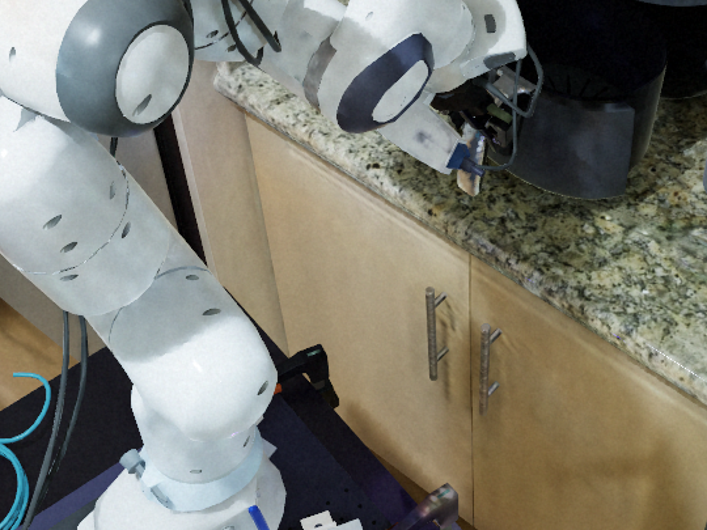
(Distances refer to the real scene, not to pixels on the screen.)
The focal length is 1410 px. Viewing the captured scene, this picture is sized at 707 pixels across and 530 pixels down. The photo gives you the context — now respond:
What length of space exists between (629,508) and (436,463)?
1.434ft

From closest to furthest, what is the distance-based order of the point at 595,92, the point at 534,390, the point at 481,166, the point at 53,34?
the point at 53,34, the point at 481,166, the point at 595,92, the point at 534,390

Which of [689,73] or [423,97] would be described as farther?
[689,73]

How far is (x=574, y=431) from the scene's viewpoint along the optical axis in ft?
5.994

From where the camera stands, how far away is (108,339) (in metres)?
1.195

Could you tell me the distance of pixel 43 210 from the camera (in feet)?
3.197

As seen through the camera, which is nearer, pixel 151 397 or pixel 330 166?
pixel 151 397

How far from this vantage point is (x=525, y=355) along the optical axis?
1.786m

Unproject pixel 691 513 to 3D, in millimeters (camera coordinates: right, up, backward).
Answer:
(420, -309, -1749)

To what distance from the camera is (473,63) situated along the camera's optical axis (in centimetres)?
135.3

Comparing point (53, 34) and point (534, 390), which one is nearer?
point (53, 34)

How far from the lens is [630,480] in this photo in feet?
5.927

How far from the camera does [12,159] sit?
955 mm

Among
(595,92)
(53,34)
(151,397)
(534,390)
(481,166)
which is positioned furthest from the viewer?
(534,390)

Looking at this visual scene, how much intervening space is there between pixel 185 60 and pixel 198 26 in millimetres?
104

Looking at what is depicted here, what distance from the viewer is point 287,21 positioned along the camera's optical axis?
1289 millimetres

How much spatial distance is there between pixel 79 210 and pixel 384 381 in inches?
47.81

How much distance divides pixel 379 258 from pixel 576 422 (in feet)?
1.125

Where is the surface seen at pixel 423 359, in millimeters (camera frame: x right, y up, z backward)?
(100, -135, -2011)

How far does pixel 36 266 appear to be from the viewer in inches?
40.21

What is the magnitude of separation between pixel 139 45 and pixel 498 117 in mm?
612

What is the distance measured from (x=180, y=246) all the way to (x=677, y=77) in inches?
31.50

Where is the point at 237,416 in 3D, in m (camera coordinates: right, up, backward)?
(-0.094, -0.124, -1.143)
